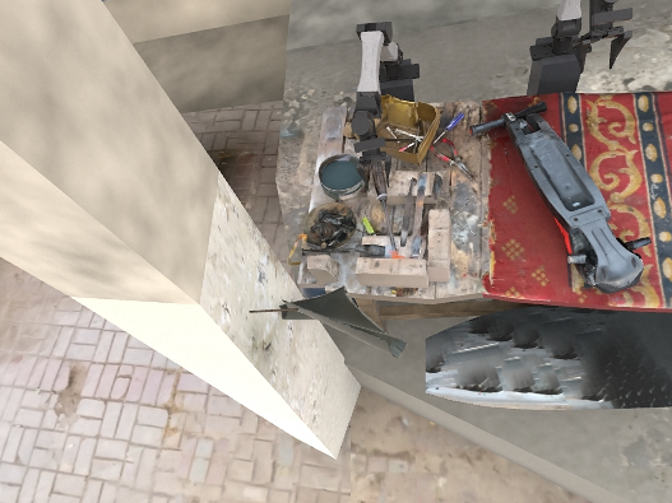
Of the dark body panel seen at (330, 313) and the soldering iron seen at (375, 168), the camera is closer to the dark body panel.
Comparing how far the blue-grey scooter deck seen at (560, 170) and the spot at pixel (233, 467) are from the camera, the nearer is the blue-grey scooter deck seen at (560, 170).
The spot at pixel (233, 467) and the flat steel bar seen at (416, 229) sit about 1.7 m from each other.
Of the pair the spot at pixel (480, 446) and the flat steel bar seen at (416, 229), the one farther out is the spot at pixel (480, 446).
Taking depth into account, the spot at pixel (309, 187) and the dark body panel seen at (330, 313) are 1.4 m apart.
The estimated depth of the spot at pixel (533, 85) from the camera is 1.9 m.
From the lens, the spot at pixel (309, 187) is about 2.7 m away.
